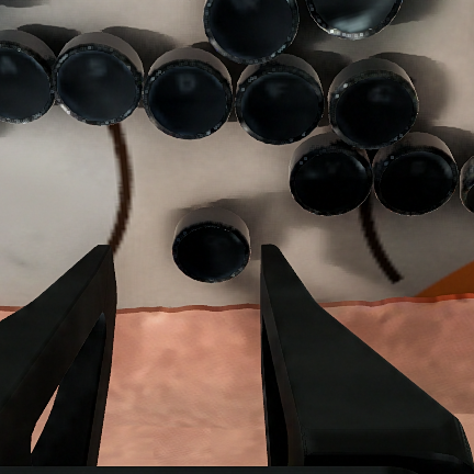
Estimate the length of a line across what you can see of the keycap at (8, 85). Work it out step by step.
Real size ≈ 1.7 cm
Endpoints: (7, 122), (12, 29)
Size in pixels = √((12 - 7)² + (122 - 29)²) = 93 px
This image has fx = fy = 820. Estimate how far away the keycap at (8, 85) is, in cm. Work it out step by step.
Depth = focal length × real size / size in pixels = 820 × 1.7 / 93 = 15.0 cm
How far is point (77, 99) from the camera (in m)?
0.153
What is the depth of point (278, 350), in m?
0.123
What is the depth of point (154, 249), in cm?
18.7
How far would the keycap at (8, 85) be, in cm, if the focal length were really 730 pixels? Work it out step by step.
Depth = focal length × real size / size in pixels = 730 × 1.7 / 93 = 13.3 cm
